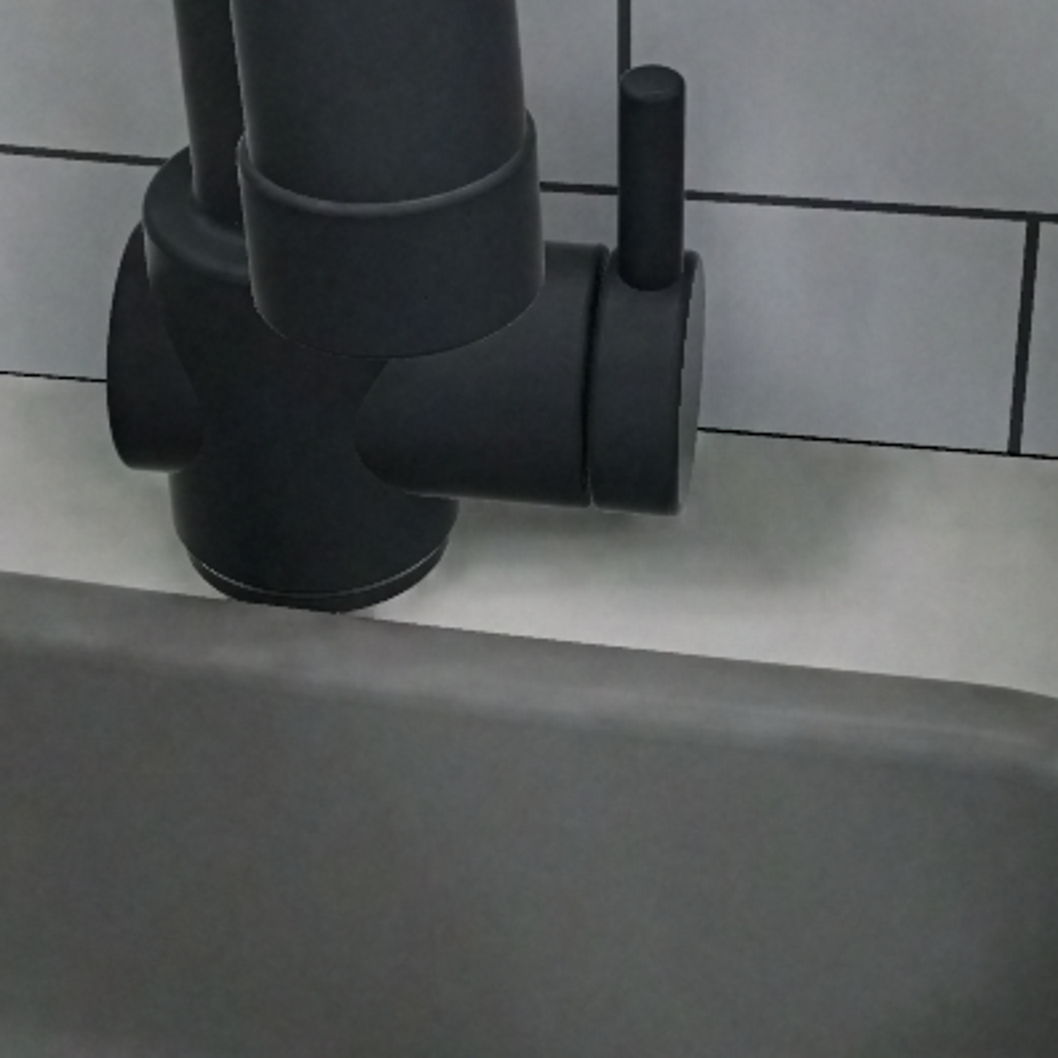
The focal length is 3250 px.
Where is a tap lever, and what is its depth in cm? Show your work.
Location: (658, 281)
Endpoints: (634, 515), (671, 69)
Span in pixels = sqrt((671 - 634)^2 + (515 - 69)^2) = 448 px
Physical span: about 5.4 cm
Distance = focal length * physical span / span in pixels = 3250 * 5.4 / 448 = 39.2 cm
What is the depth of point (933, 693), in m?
0.371
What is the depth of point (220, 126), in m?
0.372
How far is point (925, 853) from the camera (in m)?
0.371
